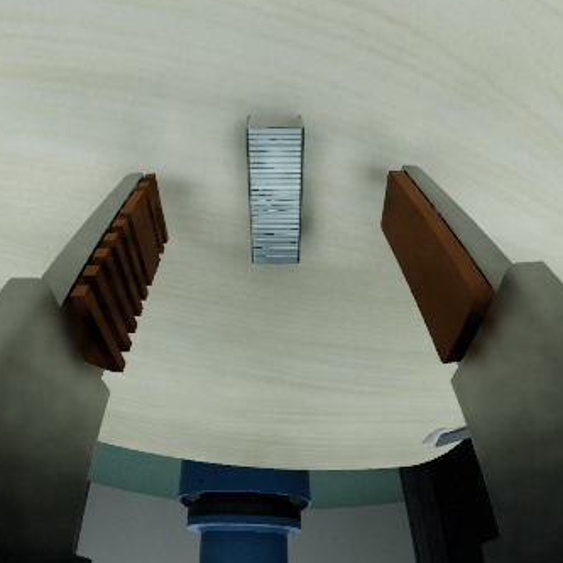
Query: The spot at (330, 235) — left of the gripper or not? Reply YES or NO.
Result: NO
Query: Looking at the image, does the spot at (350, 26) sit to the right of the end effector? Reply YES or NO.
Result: YES
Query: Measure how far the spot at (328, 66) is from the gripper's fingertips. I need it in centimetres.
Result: approx 3.2 cm
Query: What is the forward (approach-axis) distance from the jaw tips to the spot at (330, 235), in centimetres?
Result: I'd say 1.3 cm.
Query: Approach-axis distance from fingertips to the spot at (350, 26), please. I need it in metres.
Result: Roughly 0.013 m.
